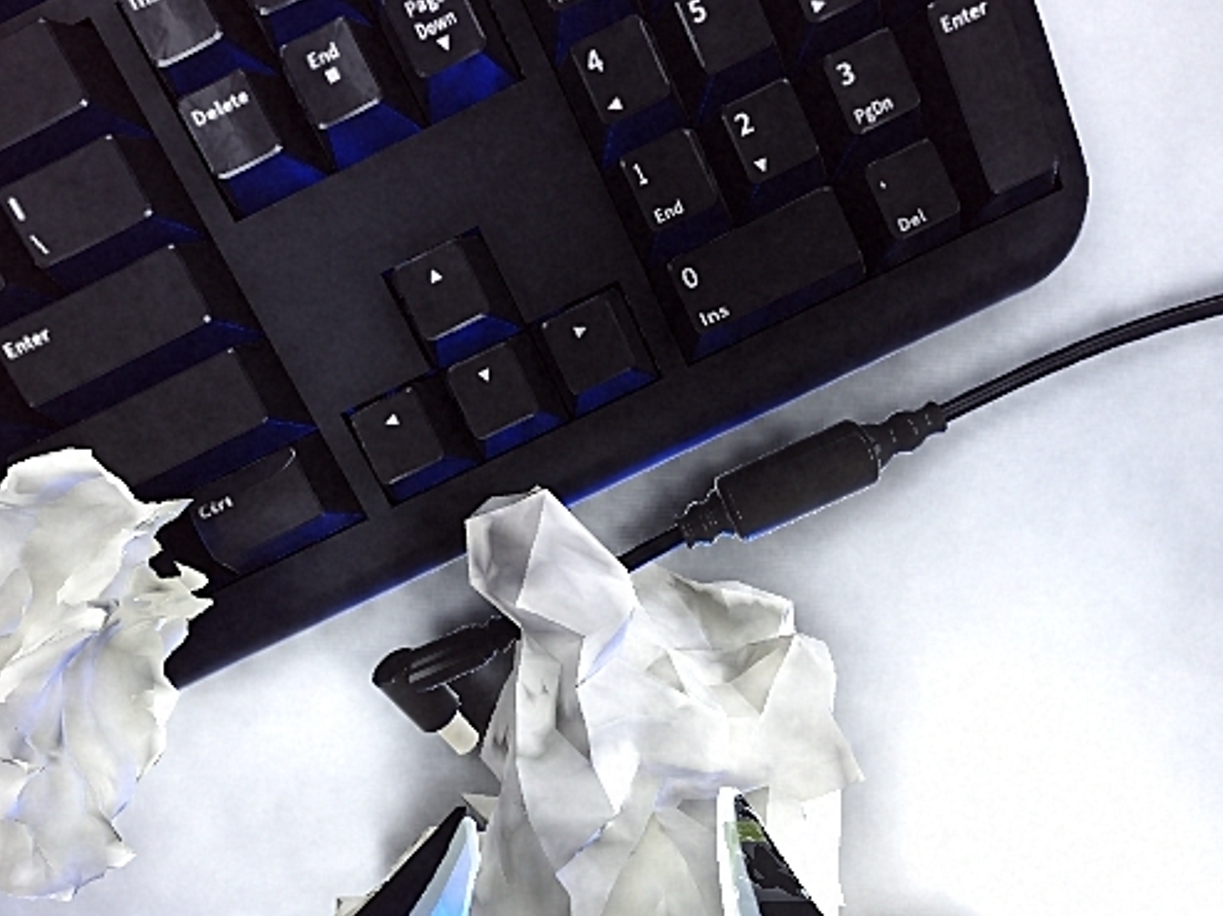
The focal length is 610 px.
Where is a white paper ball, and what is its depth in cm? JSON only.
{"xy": [638, 678], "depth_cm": 9.4}
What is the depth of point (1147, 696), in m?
0.13
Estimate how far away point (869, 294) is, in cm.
11.5
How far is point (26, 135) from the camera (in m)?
0.10
